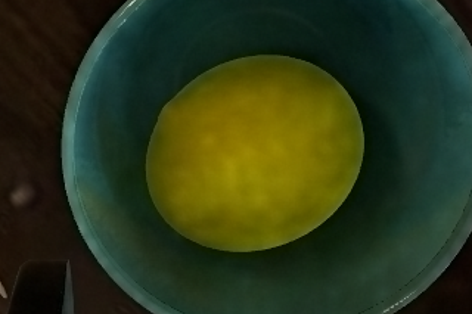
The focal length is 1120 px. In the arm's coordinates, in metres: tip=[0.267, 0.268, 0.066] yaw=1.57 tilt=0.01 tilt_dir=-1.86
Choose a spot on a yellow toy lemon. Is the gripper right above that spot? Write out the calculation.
Yellow toy lemon: at (275, 168)
Going straight down, the gripper lands at: (299, 108)
Gap right in the image ≈ -0.005 m
Gap up in the image ≈ -0.012 m
Image right, in the arm's axes = (cos(yaw), sin(yaw)) = (cos(1.57), sin(1.57)) = (0.001, 1.000)
Image up, in the arm's axes = (-sin(yaw), cos(yaw)) = (-1.000, 0.001)
Move = gap right * image right + gap up * image up = -0.005 * (0.001, 1.000) + (-0.012) * (-1.000, 0.001) = (0.012, -0.005) m
New position = tip + move = (0.267, 0.268) + (0.012, -0.005) = (0.279, 0.263) m
Distance to move = sqrt(0.012^2 + (-0.005)^2) = 0.013 m
Lined up (within 0.02 m)? 0.013 < 0.02, so yes
